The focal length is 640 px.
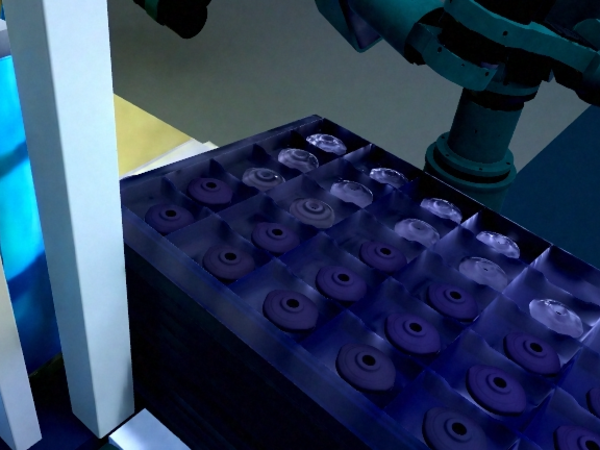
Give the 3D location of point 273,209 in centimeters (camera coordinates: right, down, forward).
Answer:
(-2.3, -1.3, 54.4)

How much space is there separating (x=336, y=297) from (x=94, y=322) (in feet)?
0.596

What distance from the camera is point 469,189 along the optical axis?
1074 mm

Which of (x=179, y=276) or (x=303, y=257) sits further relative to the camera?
(x=303, y=257)

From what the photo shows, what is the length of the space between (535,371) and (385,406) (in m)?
0.133

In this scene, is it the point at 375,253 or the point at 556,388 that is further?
the point at 375,253

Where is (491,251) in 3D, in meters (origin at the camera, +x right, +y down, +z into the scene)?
(0.166, 0.023, 0.555)

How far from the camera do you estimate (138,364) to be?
57.4 centimetres

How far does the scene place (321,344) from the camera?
437 mm

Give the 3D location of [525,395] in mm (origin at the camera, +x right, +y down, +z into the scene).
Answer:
(152, 115, 433)

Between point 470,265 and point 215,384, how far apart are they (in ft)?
0.764

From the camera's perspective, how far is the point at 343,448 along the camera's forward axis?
0.410m

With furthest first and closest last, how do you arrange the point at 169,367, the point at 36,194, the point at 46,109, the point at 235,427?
1. the point at 169,367
2. the point at 235,427
3. the point at 36,194
4. the point at 46,109

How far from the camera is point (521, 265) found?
0.541 m

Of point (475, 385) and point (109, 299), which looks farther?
point (109, 299)

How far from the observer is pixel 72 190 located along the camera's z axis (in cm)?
39.0

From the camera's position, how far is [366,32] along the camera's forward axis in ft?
1.892

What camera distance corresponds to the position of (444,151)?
1101mm

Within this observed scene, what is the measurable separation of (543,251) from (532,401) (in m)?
0.188

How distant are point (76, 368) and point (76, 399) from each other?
0.164 ft

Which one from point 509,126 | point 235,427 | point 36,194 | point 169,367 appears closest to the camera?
point 36,194

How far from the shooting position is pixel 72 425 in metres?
0.560

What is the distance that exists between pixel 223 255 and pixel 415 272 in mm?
160
